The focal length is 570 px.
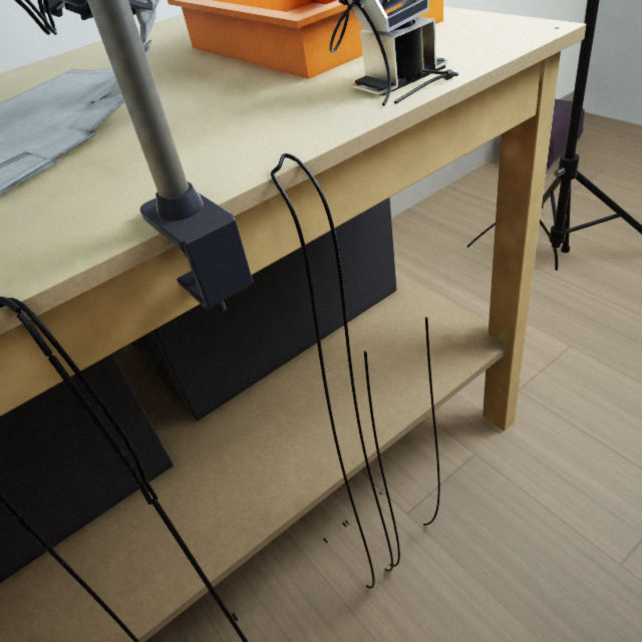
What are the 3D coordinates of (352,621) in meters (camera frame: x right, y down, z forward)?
(0.058, 0.554, 1.044)

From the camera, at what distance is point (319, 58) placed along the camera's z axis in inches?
29.44

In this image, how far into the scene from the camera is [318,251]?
3.595ft

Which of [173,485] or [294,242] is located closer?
[294,242]

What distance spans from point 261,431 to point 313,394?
0.126 m

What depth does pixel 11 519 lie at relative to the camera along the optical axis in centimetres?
86.5

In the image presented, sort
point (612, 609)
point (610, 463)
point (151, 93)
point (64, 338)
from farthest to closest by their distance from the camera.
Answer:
point (610, 463) → point (612, 609) → point (64, 338) → point (151, 93)

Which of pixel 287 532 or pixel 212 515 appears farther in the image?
pixel 287 532

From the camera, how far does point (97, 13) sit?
39.2 cm

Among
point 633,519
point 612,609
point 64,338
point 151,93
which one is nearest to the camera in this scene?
point 151,93

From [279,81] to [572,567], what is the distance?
3.240 ft

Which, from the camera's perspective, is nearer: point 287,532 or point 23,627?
point 23,627

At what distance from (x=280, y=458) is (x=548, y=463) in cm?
60.6

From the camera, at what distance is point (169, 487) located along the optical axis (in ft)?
3.282

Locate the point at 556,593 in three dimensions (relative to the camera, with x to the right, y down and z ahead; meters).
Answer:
(0.427, 0.495, 1.028)

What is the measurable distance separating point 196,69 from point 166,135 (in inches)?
18.46

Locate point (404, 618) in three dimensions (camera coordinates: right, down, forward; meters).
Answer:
(0.153, 0.543, 1.034)

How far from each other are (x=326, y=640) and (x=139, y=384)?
620 mm

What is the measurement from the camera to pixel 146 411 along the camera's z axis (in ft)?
3.751

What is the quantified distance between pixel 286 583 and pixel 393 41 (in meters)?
0.969

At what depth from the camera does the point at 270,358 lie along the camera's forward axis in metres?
1.150

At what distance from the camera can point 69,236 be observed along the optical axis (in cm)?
52.7

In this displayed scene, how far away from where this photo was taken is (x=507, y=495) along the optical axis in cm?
118.5
